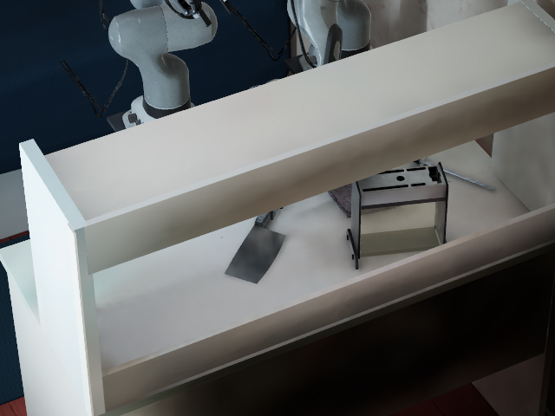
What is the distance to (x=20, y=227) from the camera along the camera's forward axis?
548.2 centimetres

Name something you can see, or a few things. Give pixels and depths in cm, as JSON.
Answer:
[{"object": "knife block", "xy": [388, 212], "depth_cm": 419.1}, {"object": "cleaver", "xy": [261, 256], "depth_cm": 428.6}]

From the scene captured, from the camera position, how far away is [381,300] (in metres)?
4.160

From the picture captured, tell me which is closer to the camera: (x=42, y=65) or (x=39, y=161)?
(x=39, y=161)

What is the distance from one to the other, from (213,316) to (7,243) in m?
1.467

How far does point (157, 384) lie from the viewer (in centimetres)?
396.5

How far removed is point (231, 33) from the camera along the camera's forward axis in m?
5.402

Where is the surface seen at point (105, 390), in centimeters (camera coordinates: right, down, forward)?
(-36.0, 38.2, 389.8)

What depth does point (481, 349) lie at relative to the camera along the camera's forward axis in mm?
4450

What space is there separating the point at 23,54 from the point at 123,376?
159.7 centimetres

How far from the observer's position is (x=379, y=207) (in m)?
4.175

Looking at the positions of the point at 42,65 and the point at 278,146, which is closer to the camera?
the point at 278,146

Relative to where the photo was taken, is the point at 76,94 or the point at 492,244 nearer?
the point at 492,244

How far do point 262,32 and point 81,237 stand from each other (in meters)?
1.978

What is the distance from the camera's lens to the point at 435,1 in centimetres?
469.1

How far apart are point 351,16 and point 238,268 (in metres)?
0.740

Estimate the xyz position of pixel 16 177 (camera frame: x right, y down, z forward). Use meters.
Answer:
(-0.750, -0.089, 5.362)

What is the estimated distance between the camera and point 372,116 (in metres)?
3.836
